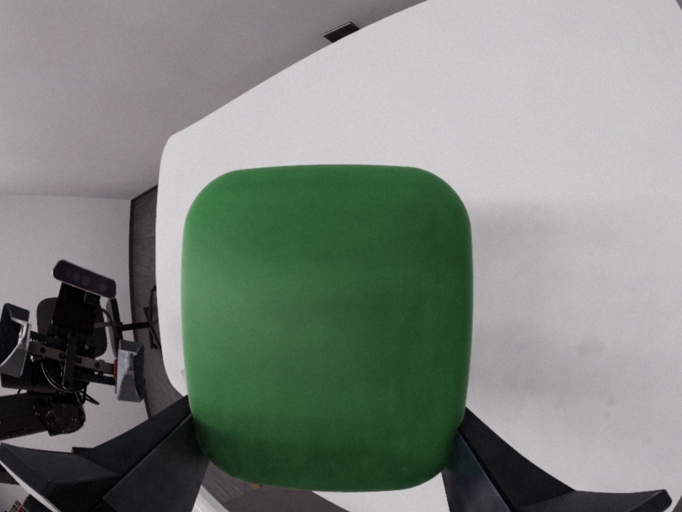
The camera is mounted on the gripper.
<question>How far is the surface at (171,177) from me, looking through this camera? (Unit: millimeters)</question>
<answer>447</answer>
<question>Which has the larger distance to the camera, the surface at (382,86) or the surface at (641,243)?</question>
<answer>surface at (382,86)</answer>
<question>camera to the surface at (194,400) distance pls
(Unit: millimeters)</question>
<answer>74</answer>
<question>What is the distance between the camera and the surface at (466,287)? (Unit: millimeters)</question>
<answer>74</answer>
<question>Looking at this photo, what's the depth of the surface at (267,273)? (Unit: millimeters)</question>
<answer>70</answer>
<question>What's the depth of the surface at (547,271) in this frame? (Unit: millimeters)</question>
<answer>136</answer>
